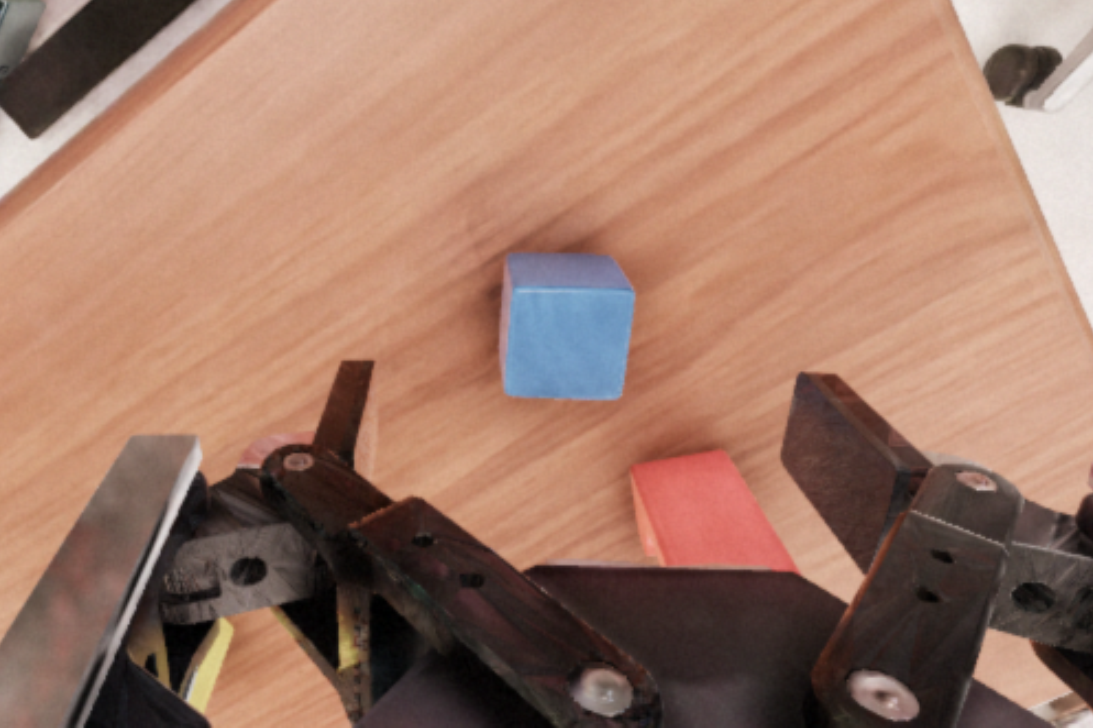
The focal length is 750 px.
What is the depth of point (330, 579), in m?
0.116
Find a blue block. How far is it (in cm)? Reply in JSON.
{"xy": [577, 295], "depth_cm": 18.1}
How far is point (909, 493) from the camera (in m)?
0.118
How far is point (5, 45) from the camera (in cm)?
85.2
